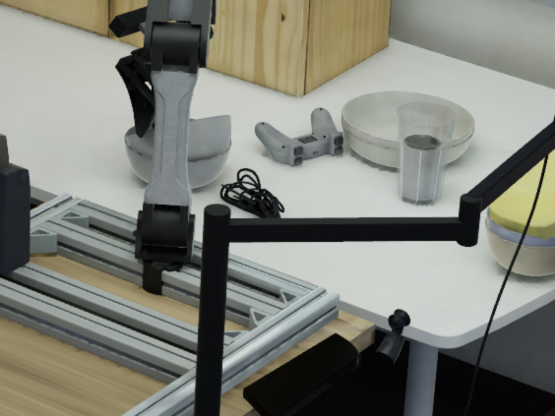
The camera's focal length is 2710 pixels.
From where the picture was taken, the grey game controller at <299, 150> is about 4.4 m away.
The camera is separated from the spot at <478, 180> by 4.4 m.
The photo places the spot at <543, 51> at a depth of 4.8 m.
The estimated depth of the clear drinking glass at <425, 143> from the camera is 4.2 m.
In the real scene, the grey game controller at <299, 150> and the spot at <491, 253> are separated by 0.4 m, point to point.
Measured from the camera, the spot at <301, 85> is 4.6 m away.
